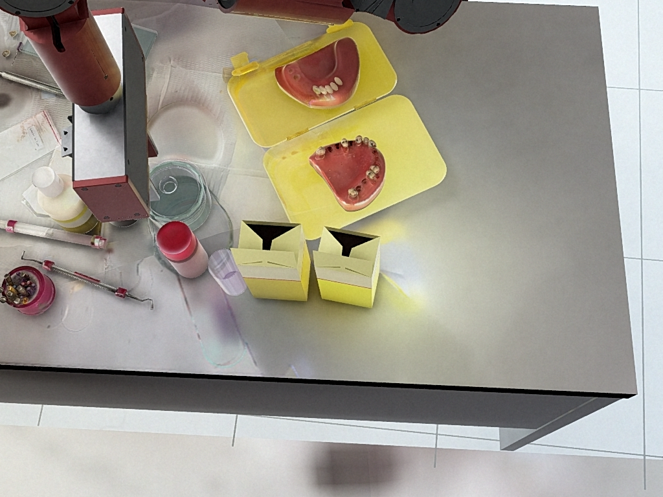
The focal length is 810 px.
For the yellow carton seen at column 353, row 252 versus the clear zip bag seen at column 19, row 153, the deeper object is the clear zip bag.
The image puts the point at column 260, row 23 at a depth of 0.951 m.
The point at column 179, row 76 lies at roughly 0.934 m from the camera.
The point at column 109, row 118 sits 0.640 m from the camera.
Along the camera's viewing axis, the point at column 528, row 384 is 0.805 m out.
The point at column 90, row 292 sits 0.857 m from the camera.
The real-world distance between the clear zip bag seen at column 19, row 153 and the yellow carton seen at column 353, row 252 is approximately 0.426 m.
